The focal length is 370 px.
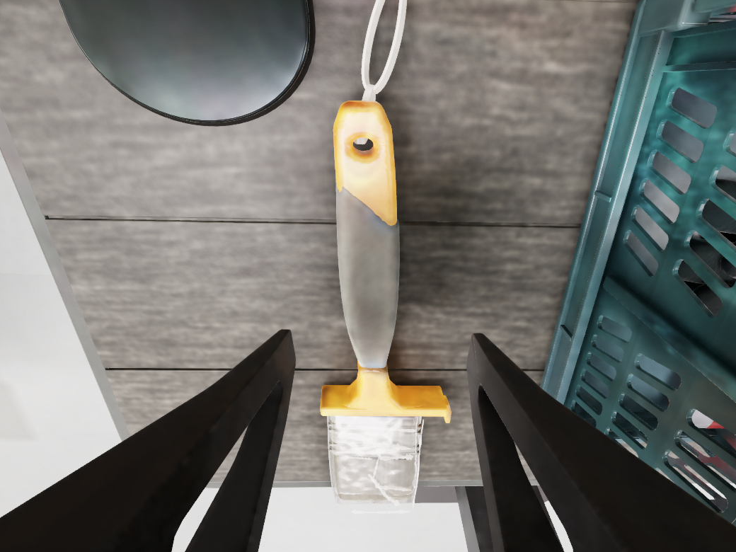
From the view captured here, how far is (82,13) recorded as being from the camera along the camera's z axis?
120mm

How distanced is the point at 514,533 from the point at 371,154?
11.0cm

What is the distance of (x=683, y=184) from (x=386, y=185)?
121 millimetres

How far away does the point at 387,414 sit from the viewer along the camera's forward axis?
7.14 inches

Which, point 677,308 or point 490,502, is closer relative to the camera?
point 490,502

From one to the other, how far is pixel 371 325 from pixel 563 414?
0.305 ft

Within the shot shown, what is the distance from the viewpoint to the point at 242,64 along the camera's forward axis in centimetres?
12.6

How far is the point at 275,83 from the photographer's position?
0.128 m

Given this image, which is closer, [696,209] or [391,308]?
[696,209]

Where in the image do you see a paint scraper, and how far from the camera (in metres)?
(369,474), 0.206 metres

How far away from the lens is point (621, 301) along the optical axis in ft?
0.440

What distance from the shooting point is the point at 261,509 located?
9.1 cm

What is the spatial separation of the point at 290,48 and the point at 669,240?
0.458 feet

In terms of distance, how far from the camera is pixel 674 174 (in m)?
0.140

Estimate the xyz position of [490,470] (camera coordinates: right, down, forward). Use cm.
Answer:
(3.0, 4.8, 9.0)

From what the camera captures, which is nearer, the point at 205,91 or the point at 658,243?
the point at 205,91

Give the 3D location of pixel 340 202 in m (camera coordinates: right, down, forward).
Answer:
(-0.009, -0.026, 0.128)

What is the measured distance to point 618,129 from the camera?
131mm
